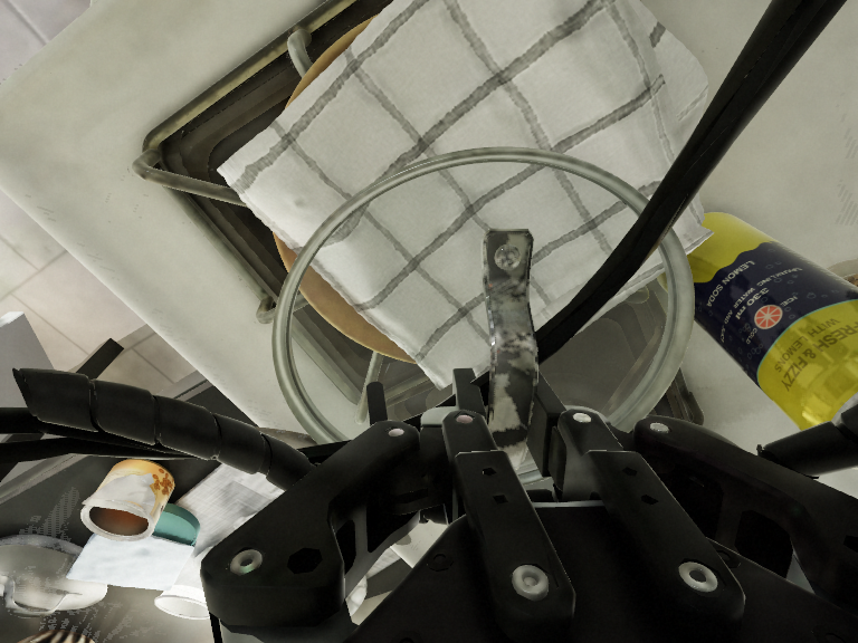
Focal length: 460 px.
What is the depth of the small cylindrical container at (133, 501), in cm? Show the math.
Actual size ≈ 8.0 cm
Edge pixels: (99, 486), (160, 514)
Size in the image = √((160 - 99)² + (514 - 486)²) = 67 px
Depth = focal length × actual size / size in the image = 460 × 8.0 / 67 = 54.9 cm
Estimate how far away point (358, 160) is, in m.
0.19
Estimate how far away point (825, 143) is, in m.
0.26
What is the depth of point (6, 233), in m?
1.20
